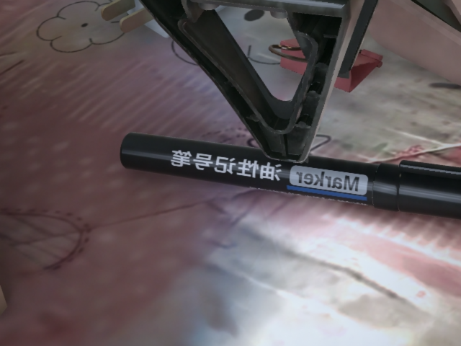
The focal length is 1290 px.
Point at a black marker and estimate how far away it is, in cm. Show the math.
Pixel: (274, 173)
Edges: (120, 149), (373, 184)
Apparent size = sqrt((373 - 120)^2 + (184 - 149)^2) = 255 px
Actual size: about 9.0 cm
Distance from the camera = focal length * actual size / apparent size = 1290 * 9.0 / 255 = 45.5 cm
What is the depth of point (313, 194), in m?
0.424
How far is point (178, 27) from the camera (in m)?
0.365
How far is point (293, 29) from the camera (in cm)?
34.0
